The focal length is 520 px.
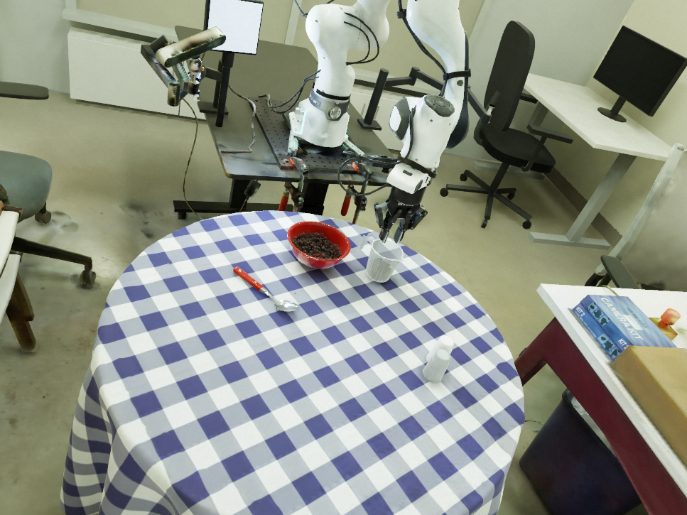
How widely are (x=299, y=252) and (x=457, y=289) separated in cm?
44.9

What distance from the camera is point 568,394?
1.75m

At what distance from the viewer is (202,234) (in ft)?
4.19

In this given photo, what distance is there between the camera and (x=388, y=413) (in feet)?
3.30

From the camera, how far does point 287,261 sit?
128.7 cm

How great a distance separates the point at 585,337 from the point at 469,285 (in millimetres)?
1364

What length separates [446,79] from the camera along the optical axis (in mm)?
1172

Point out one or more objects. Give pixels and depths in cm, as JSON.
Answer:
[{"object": "red bowl", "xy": [308, 260], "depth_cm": 124.8}, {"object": "blue carton", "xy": [607, 312], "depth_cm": 138.4}]

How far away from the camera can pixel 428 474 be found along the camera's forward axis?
3.028 ft

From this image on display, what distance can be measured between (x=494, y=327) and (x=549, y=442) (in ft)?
2.39

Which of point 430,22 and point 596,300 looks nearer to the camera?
point 430,22

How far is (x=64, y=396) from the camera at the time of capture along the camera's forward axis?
1650 millimetres

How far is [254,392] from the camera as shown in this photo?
3.151ft

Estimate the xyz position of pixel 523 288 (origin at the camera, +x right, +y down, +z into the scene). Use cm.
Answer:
(100.5, 17.4, 286.5)

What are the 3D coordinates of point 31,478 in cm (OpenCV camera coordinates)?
(-86.3, 61.2, 143.9)

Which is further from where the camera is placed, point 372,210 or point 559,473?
point 372,210

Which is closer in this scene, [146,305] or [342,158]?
[146,305]

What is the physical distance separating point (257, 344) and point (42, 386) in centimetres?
101.5
